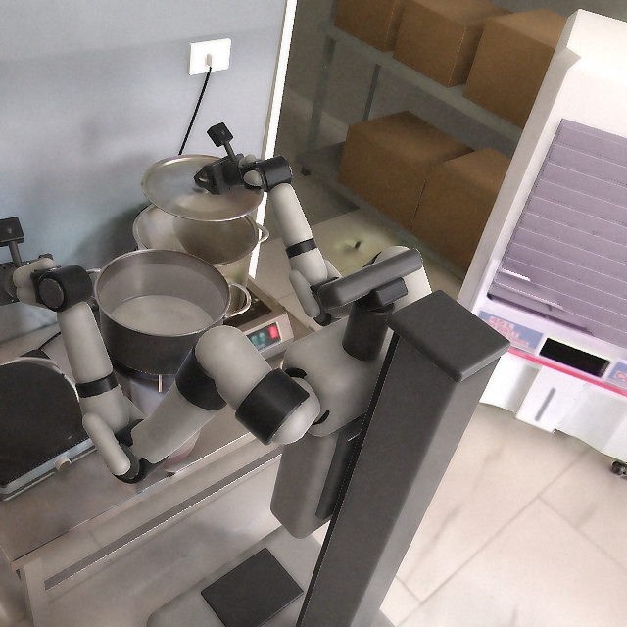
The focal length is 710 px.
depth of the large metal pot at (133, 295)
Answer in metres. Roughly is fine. 1.5
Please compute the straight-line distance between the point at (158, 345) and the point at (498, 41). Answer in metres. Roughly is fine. 1.8
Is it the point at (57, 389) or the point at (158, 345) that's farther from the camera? point at (57, 389)
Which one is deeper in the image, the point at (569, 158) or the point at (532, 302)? point at (532, 302)
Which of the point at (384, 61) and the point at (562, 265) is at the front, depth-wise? point at (562, 265)
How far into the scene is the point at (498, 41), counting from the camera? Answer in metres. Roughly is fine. 2.5
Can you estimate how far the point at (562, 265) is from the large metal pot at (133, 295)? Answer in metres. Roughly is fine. 1.2
